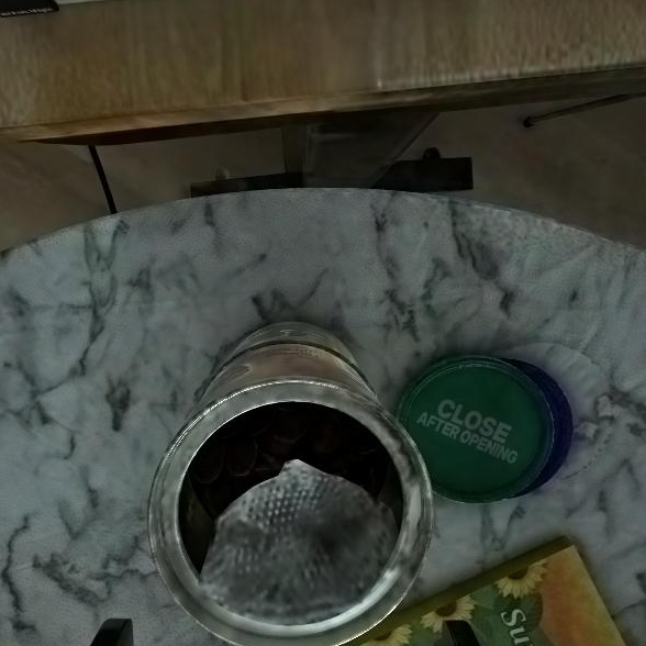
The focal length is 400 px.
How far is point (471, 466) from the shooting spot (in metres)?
0.247

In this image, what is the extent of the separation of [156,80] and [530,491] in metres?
0.341

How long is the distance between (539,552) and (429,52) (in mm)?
317

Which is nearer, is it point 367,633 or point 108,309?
point 108,309

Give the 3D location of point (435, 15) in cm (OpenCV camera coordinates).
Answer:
(6.9, -19.2, 24.2)

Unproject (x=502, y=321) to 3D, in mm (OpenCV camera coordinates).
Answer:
(106, -2, 247)

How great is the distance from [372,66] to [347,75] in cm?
1.7

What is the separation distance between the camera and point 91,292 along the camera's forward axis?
22.9cm

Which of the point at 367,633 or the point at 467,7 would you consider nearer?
the point at 467,7

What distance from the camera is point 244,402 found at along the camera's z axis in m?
0.120

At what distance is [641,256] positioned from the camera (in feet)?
0.807

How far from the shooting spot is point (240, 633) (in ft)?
0.422

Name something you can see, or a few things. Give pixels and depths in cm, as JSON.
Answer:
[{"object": "green plastic can lid", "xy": [509, 424], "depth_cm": 24.3}, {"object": "open can", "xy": [318, 479], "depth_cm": 14.4}]

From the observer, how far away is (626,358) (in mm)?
255

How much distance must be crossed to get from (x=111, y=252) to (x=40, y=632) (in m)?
0.249

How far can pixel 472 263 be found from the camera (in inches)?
9.47

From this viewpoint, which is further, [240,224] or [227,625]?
[240,224]

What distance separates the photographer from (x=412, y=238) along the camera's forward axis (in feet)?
0.775
